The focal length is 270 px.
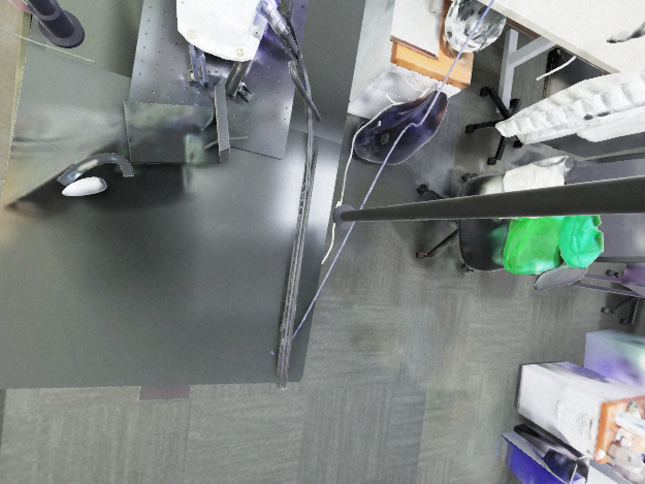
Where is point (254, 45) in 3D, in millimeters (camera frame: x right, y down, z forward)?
(-134, -385, 540)

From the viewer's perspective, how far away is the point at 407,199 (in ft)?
5.82

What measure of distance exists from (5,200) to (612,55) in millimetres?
2132

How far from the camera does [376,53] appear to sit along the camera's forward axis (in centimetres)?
121.7

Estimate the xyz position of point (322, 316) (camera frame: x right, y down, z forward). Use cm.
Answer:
(0.1, 43.7, 161.1)

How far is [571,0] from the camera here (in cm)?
112.2

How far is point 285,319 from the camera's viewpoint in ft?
2.07

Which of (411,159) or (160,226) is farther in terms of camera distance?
(411,159)

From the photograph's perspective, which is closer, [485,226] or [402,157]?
[485,226]

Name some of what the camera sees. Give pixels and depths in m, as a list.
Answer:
- white jacket (591, 99): 1.049 m
- office chair (483, 236): 1.342 m
- small white oval gadget (89, 187): 0.474 m
- black rectangular slab (158, 146): 0.530 m

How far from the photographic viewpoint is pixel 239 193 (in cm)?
60.1

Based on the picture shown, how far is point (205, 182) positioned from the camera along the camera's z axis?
0.58 metres

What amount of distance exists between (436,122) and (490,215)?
3.900ft

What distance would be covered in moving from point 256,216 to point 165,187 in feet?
0.61

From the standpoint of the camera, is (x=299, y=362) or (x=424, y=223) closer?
(x=299, y=362)

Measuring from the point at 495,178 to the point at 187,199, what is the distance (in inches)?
55.48

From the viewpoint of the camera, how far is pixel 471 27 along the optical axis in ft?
3.71

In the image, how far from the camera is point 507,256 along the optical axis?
1377mm
